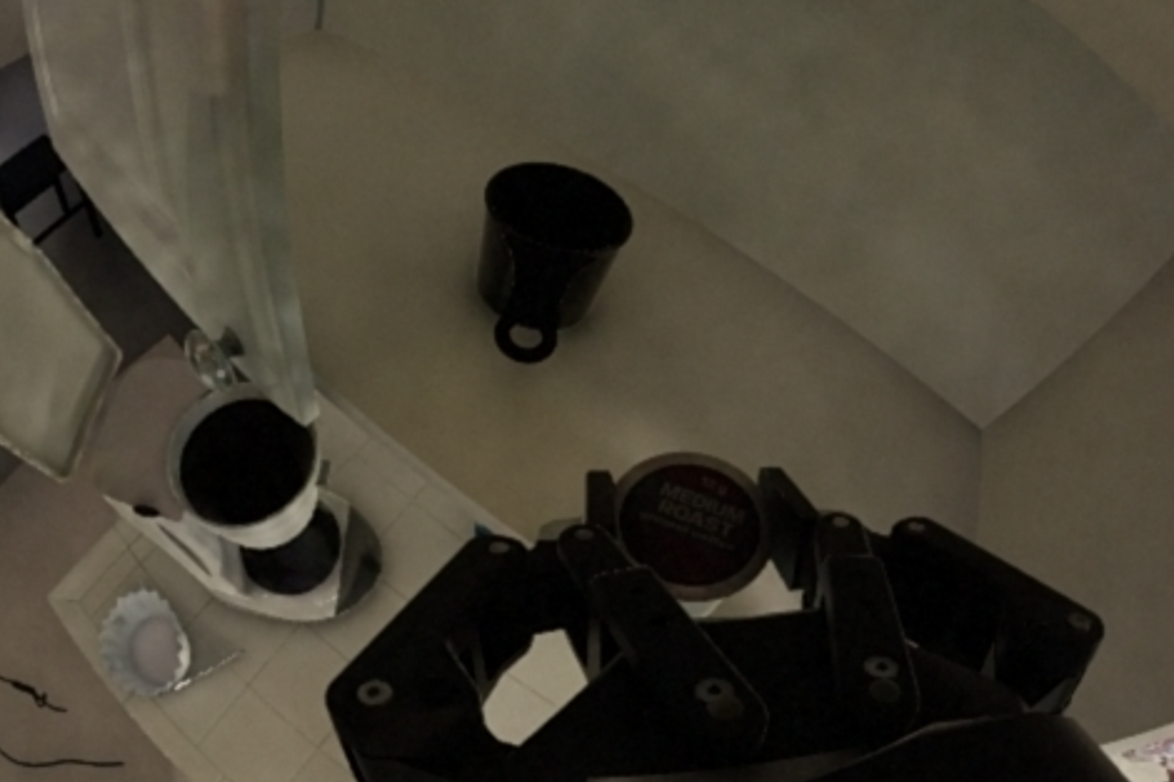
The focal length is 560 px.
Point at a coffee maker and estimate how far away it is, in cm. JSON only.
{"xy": [256, 473], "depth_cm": 44.6}
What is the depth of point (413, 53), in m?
0.431
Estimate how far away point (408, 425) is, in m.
0.243
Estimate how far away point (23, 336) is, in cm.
28.0
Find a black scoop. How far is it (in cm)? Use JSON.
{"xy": [530, 228], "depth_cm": 32.4}
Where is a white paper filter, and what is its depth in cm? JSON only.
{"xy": [153, 630], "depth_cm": 48.9}
